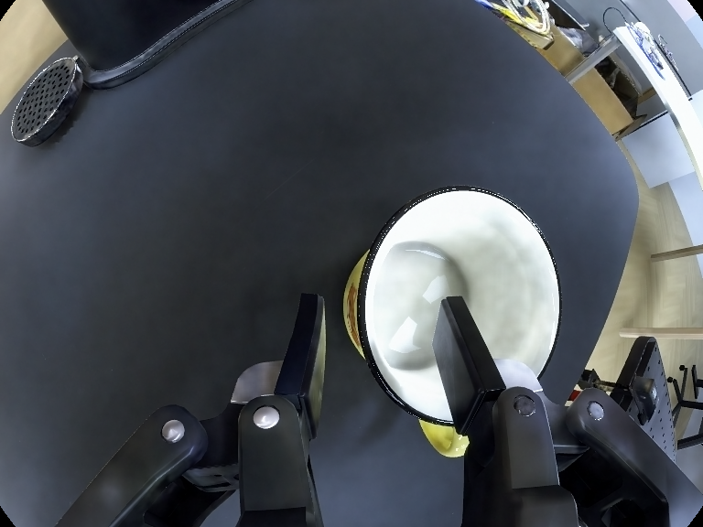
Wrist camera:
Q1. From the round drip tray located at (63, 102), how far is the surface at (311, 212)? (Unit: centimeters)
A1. Roughly 23.9 centimeters

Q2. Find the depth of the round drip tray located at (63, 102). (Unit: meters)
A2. Roughly 0.131 meters

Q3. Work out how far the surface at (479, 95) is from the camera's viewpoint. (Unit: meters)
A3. Roughly 0.224 meters

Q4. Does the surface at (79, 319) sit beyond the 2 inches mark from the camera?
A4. Yes

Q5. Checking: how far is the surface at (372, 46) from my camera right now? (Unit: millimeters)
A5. Roughly 213 millimeters

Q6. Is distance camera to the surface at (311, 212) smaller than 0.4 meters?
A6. Yes

